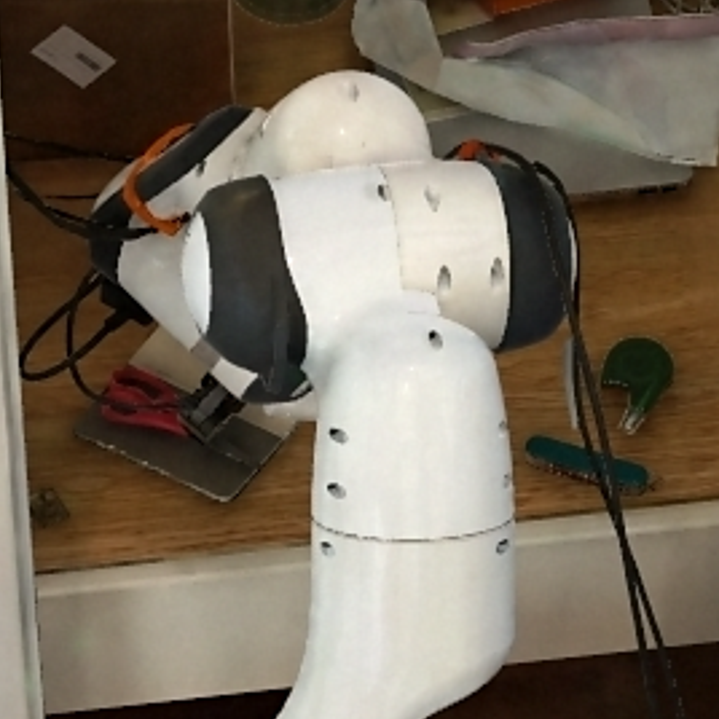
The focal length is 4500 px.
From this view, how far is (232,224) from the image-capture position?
244.3cm

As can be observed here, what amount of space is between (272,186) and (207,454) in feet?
2.369

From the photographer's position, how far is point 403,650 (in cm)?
240.9

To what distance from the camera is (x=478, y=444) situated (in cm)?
240.0

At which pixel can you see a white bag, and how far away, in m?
(637,84), 3.368 m

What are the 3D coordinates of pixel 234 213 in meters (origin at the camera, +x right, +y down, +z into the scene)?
(-0.068, -0.079, 2.446)

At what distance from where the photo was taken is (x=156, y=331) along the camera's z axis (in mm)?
3244

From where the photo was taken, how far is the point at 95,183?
11.007ft

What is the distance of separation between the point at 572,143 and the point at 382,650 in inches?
39.79

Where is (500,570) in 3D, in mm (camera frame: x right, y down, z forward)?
(76, 113, 2424)

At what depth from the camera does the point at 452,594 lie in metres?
2.405

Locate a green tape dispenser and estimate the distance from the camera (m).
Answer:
(634, 363), 3.215 m

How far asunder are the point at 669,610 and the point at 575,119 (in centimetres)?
39.1

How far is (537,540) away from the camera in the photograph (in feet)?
10.297

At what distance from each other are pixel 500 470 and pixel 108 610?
76.0 centimetres

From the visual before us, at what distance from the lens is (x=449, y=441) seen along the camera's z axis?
239.0cm
